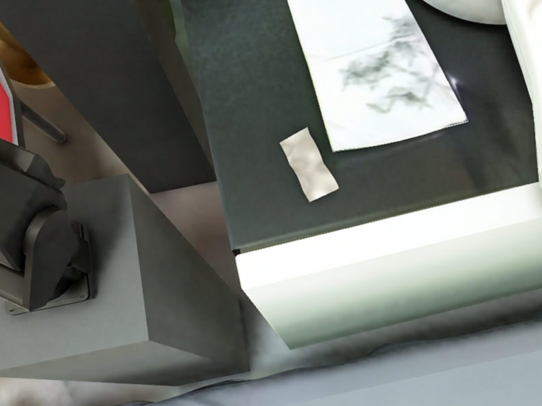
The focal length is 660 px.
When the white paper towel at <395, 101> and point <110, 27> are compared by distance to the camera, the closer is the white paper towel at <395, 101>.
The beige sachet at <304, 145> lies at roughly 54.6 cm from the camera.
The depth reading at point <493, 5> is 48.7 cm.
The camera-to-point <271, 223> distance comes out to 53.6 cm.
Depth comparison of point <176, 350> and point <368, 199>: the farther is point <176, 350>.
